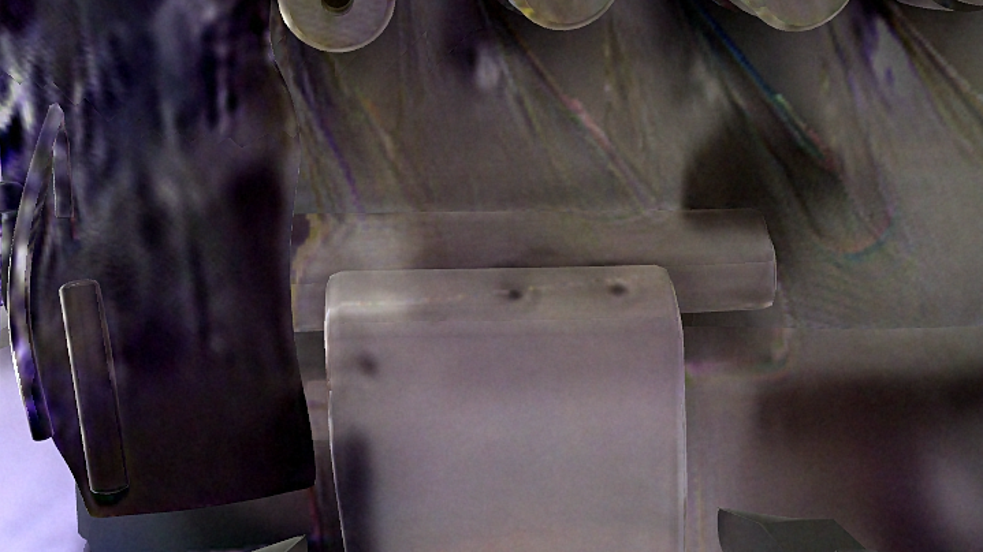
Input: The surface at (51, 380) sideways from the fingers: how far? Answer in mm. Tell me briefly.
Output: Maybe 90 mm to the left.
Input: Q: in the tool frame, how should the end effector translate to align with the surface at (815, 197)? Answer in mm. Answer in a sentence.
Output: Move the gripper 61 mm to the right and 65 mm up.
Input: alignment move for the surface at (972, 402)? Answer in mm. Answer in a sentence.
Output: Shift 100 mm to the right and 21 mm up.
Input: Per the end effector's camera, does it need to go up or down to point at the surface at (51, 380)? Answer in a sentence.
Output: It's up.
Input: Distance from the jaw tips to the surface at (815, 197) along the approach axis? Answer in mm. Tell me briefly.
Output: 9 mm from the fingertips.
Input: Would moving the gripper 40 mm in its pointing direction leave it still before the surface at (972, 402)?
Output: No.
